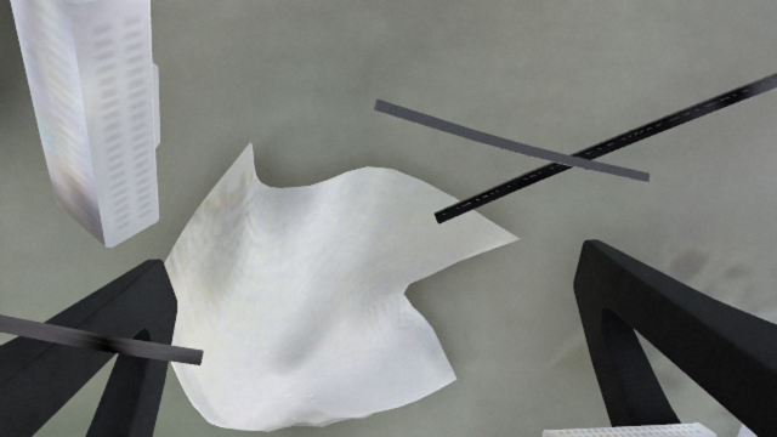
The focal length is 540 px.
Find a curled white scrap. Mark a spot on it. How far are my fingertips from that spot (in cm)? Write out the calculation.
Where the fingertips would meet: pixel (375, 271), depth ≈ 11.7 cm
Curled white scrap: pixel (332, 304), depth ≈ 13.0 cm
Forward = object depth - fingertip depth = 13.0 - 11.7 = 1.3 cm
Right of the fingertips ≈ -1.1 cm
Down from the fingertips ≈ 0.9 cm
Straight-line distance = √(forward² + right² + down²) = √(1.3² + (-1.1)² + 0.9²) = 1.9 cm
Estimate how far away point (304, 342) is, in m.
0.129
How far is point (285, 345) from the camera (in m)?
0.127
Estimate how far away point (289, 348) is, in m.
0.128
